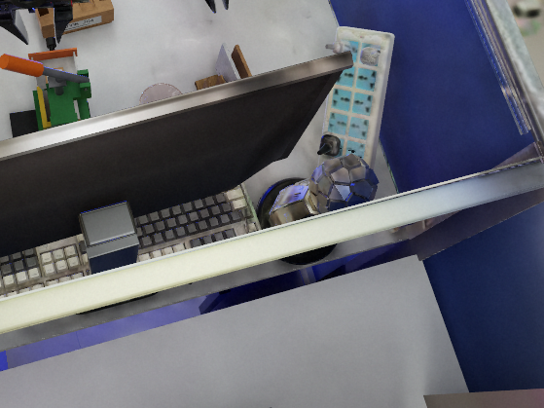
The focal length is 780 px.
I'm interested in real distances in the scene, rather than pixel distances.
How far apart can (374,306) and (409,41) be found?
452 mm

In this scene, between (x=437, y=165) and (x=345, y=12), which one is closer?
(x=437, y=165)

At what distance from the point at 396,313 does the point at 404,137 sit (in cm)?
30.1

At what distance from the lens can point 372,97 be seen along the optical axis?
1280mm

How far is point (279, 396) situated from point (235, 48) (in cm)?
58.0

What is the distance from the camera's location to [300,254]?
1.322 m

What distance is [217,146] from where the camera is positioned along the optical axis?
0.916 m

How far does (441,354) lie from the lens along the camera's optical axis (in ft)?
4.448

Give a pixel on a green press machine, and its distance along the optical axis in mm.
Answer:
(67, 90), 1157 mm

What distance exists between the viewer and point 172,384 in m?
1.256

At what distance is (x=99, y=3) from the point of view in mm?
1339

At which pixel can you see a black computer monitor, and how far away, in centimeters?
(120, 163), 86.9 centimeters

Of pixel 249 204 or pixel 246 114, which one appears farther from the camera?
pixel 249 204

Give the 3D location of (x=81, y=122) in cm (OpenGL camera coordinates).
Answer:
(-19.6, 8.4, -78.9)

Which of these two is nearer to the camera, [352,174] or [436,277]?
[352,174]

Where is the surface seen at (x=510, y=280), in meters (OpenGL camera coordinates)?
(0.339, -0.108, -1.131)

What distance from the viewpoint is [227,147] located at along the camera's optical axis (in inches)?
36.42

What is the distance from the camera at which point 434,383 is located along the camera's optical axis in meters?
1.341

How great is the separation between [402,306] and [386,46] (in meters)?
0.446
